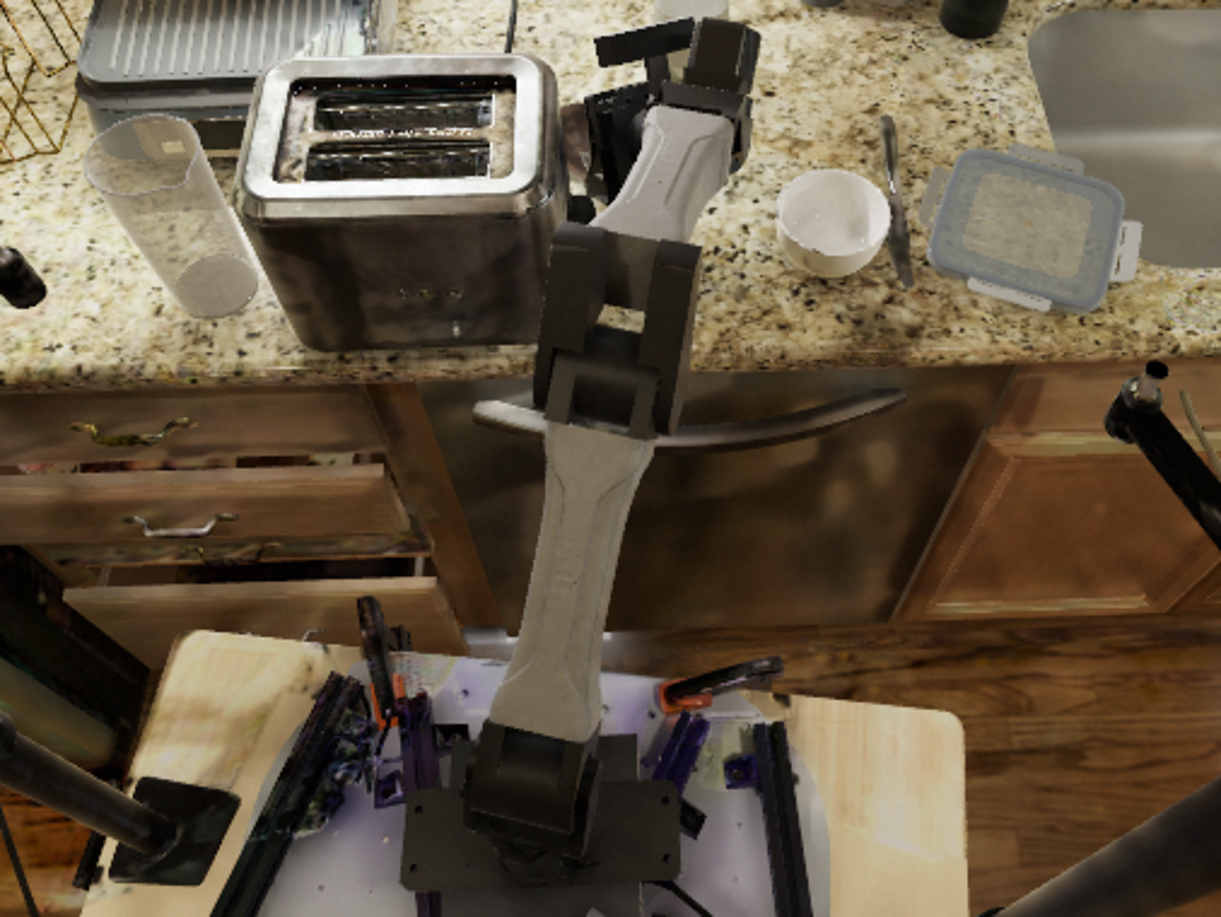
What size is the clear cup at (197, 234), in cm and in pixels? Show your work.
True size ≈ 19.0 cm
Opposite edges: (118, 123), (247, 303)
Size in the image = sqrt((247 - 118)^2 + (303 - 123)^2) = 221 px
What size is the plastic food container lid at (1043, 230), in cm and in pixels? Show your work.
True size ≈ 21.1 cm
Opposite edges: (924, 195), (1136, 258)
Size in the image = sqrt((1136 - 924)^2 + (258 - 195)^2) = 221 px
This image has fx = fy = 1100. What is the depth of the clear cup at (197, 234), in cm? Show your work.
Distance from the camera = focal length * true size / size in the image = 1100 * 19.0 / 221 = 94.6 cm
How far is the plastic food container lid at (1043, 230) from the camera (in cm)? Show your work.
Distance from the camera = focal length * true size / size in the image = 1100 * 21.1 / 221 = 105.0 cm
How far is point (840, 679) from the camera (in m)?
1.786
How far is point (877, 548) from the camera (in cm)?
146.4
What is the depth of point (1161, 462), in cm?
69.7
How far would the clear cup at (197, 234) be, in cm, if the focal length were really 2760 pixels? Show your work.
Distance from the camera = focal length * true size / size in the image = 2760 * 19.0 / 221 = 237.3 cm
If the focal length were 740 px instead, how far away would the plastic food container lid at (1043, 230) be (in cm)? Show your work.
Distance from the camera = focal length * true size / size in the image = 740 * 21.1 / 221 = 70.7 cm
